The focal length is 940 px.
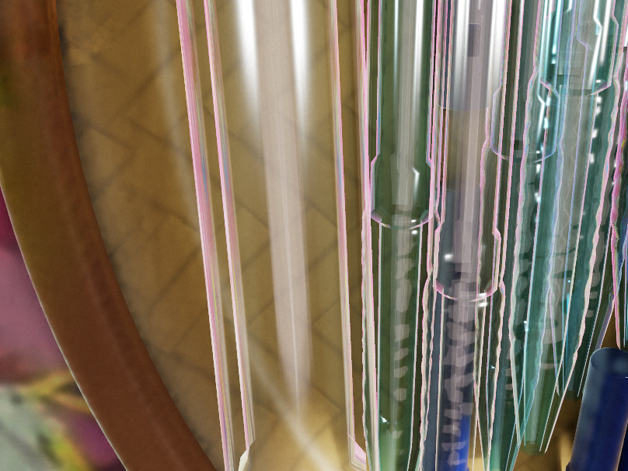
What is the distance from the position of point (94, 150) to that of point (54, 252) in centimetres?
1.4

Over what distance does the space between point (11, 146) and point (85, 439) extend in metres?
0.056

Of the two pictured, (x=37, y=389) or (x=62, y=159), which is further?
(x=37, y=389)

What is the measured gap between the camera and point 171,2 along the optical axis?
119 millimetres

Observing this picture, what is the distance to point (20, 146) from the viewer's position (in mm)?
109

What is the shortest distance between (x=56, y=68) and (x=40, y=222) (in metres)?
0.018

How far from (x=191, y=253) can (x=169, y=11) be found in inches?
1.28

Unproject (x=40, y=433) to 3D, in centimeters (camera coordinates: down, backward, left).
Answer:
(3.1, -14.6, 4.2)

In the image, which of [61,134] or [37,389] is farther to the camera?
[37,389]

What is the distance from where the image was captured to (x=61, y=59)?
0.366 ft

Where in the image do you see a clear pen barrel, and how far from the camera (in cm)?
(552, 162), 11.0 cm

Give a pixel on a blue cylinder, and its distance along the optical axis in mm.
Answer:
(591, 451), 130 mm

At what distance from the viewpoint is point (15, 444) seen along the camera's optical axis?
5.77 inches

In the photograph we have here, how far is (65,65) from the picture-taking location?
0.369ft

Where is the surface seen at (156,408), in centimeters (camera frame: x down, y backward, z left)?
(2.3, -12.4, 2.1)

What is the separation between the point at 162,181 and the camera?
0.410ft

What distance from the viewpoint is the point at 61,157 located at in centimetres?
11.1

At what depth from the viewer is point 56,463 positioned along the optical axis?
0.148m
